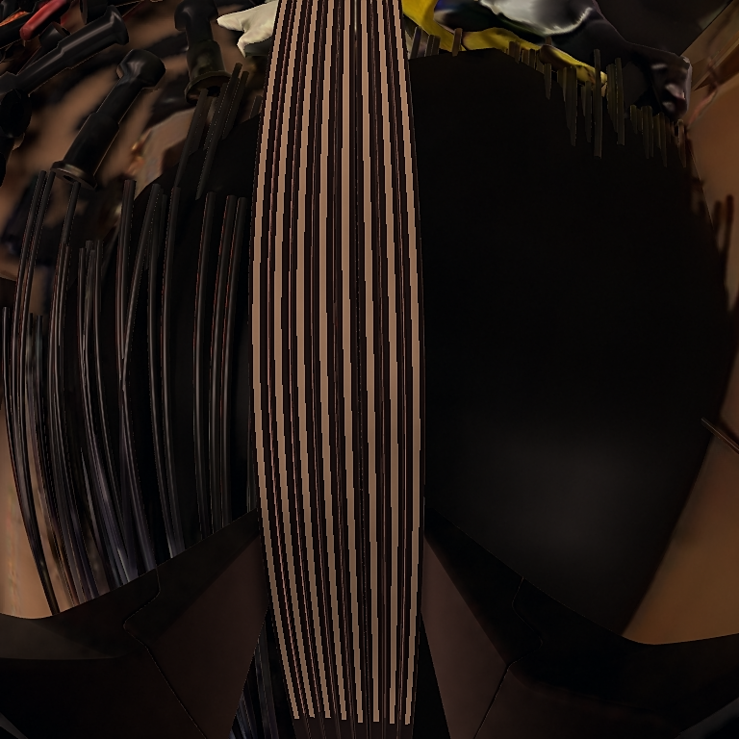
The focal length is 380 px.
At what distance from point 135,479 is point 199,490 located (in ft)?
0.088

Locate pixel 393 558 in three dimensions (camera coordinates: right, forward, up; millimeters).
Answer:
(4, 67, -36)

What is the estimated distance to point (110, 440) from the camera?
0.429ft

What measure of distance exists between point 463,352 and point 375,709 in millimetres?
109

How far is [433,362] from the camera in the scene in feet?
0.409

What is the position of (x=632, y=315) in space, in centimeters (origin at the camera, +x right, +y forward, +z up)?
(10.4, 12.7, 2.1)

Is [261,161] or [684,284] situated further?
[684,284]

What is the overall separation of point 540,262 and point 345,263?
96mm

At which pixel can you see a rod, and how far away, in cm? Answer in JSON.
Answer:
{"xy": [373, 682], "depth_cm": 6.7}

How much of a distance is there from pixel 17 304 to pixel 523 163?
8.84 inches

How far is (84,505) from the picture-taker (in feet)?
0.451

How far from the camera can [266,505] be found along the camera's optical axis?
0.065 metres

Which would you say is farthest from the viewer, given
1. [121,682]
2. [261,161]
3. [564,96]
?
[564,96]

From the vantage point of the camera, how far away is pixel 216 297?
0.118 metres

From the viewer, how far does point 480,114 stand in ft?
0.436

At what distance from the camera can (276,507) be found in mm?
70

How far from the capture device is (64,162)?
4.44 inches
